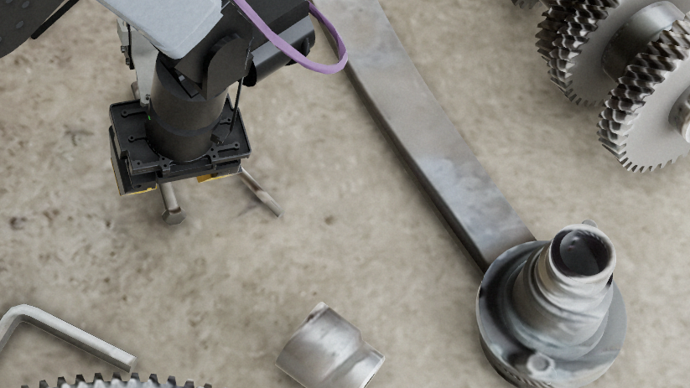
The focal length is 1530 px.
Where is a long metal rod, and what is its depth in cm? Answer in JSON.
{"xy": [173, 209], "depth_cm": 130.4}
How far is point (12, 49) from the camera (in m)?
0.867
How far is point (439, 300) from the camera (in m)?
1.309
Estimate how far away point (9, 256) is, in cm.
128.9
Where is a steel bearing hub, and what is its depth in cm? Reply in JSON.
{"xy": [553, 312], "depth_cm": 120.5}
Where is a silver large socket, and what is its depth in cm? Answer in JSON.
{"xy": [319, 360], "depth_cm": 120.7}
